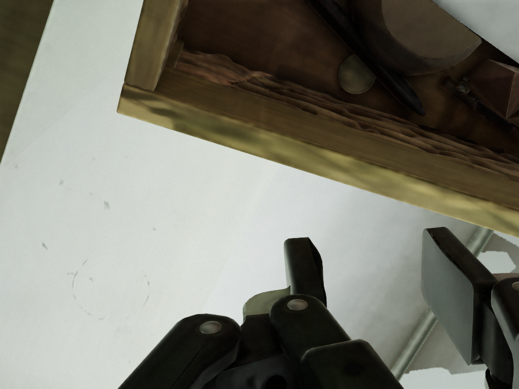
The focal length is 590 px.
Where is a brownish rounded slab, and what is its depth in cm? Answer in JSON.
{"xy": [403, 34], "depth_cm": 27.2}
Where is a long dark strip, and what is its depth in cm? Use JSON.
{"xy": [329, 15], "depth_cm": 28.1}
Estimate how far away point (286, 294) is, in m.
0.138
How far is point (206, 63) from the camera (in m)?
0.274
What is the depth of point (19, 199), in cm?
53.9
